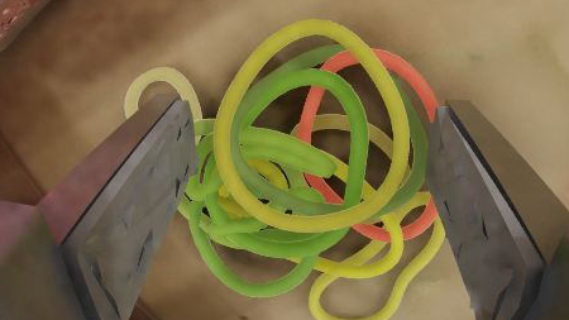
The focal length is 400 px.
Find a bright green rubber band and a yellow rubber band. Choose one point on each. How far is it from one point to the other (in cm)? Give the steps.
Bright green rubber band: pixel (350, 196), depth ≈ 7.0 cm
Yellow rubber band: pixel (383, 84), depth ≈ 6.1 cm
Offset in the image plane ≈ 1.9 cm
Depth offset = 7.0 − 6.1 = 0.9 cm
Total distance = √(offset in the image plane² + depth offset²) = √(1.9² + 0.9²) = 2.1 cm
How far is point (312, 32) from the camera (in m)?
0.06
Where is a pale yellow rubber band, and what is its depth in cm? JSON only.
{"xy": [162, 75], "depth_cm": 7.7}
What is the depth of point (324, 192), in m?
0.08
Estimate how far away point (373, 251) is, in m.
0.09
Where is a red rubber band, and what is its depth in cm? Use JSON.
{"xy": [411, 75], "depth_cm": 7.0}
